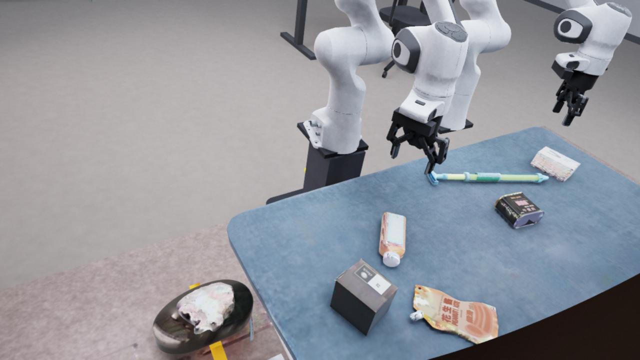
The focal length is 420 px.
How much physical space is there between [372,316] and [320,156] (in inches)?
26.94

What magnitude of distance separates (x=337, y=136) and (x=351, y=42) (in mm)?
307

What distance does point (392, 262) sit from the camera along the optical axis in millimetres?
1009

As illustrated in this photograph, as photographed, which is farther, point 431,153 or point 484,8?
point 484,8

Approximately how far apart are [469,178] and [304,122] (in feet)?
1.918

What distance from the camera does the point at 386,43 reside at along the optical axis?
1.196 metres

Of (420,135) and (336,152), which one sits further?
(336,152)

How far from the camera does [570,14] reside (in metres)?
1.175

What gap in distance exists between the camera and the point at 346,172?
1.424 metres

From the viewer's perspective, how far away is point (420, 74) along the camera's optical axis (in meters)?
0.876

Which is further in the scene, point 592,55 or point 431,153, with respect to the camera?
point 592,55

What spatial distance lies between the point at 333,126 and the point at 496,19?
66.0 centimetres

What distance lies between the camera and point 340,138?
1335 millimetres

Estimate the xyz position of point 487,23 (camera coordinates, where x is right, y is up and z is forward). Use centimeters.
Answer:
(55.6, 52.1, 138.8)

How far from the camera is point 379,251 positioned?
1.043m

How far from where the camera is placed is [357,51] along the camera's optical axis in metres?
1.155

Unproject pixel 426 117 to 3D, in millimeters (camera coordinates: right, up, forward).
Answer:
(218, 127, 854)

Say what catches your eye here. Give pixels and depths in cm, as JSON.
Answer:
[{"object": "orange bottle", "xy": [392, 241], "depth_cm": 103.3}, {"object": "orange spout pouch", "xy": [441, 315], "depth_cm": 91.3}, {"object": "light green tube", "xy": [516, 177], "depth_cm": 135.8}, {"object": "black box", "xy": [351, 288], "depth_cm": 84.4}, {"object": "white box", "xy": [557, 169], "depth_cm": 141.4}]
